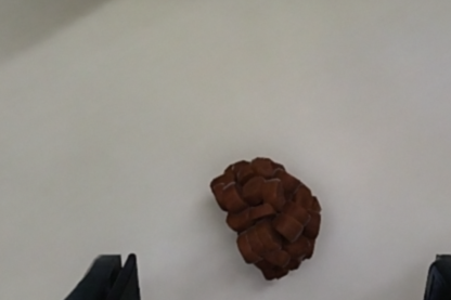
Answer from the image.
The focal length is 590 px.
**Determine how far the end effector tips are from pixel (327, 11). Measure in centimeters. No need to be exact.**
9 centimetres

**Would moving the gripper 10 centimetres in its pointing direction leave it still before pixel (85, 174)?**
No

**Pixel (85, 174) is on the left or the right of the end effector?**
Left

